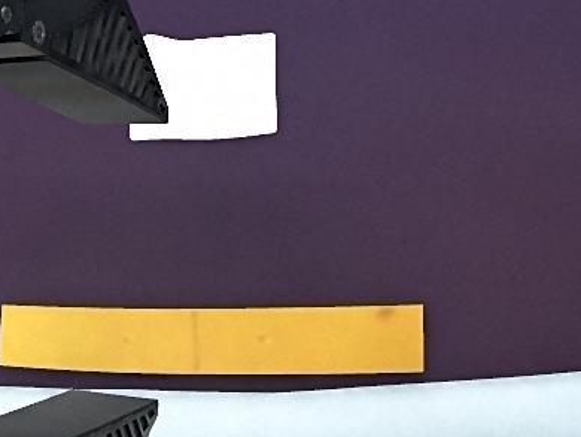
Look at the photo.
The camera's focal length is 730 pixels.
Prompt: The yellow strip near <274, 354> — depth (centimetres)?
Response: 26.2cm

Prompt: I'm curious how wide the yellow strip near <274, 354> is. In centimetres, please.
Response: 2.5cm

